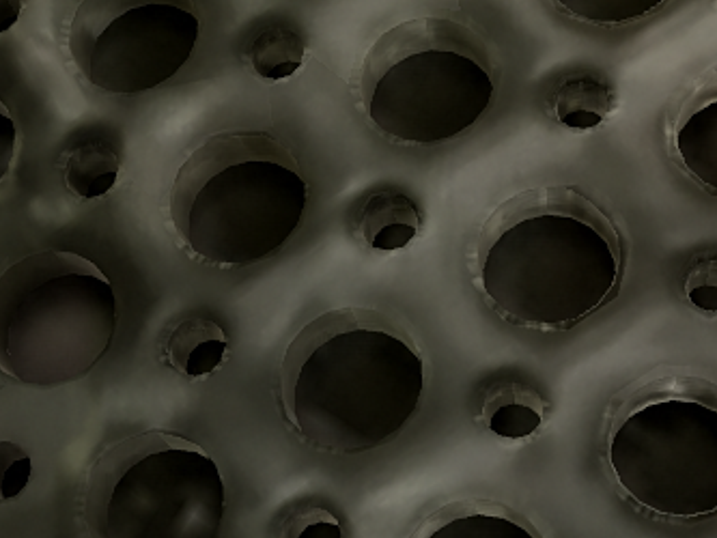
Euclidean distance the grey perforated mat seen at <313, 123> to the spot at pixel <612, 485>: 0.079 m
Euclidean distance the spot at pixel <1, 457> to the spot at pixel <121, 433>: 0.025 m
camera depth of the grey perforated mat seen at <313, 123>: 0.311 m
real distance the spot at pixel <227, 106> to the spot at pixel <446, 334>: 0.056 m
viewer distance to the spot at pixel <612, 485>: 0.288 m
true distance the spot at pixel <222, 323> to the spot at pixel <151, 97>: 0.043 m
